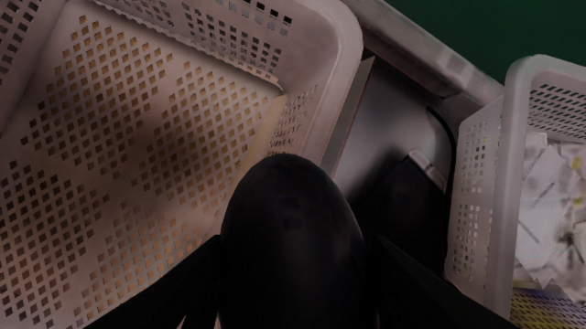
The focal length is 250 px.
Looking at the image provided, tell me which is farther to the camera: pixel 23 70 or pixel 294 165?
pixel 23 70

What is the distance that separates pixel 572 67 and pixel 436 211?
209 mm

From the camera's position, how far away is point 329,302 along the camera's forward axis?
0.252 feet

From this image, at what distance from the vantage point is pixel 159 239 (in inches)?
10.29

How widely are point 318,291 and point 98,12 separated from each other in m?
0.331

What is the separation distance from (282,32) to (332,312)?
206mm

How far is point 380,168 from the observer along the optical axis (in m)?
0.340

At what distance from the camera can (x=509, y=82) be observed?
25.5 cm

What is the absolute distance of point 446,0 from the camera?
1.259 ft

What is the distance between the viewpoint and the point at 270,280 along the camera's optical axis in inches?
3.00

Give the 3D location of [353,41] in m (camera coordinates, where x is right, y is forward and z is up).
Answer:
(0.041, 0.168, 0.082)

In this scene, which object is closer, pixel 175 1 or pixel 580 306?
pixel 175 1

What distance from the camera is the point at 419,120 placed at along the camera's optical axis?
1.151 ft

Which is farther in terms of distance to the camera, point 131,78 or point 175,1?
point 131,78

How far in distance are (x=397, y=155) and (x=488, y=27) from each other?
0.266 meters

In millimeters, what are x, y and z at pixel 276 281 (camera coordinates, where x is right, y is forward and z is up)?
(-5, 76, -36)

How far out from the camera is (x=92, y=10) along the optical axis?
0.253 meters

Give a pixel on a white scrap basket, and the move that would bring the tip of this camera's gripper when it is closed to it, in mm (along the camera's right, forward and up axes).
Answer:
[515,95], offset (218, 151, 100)
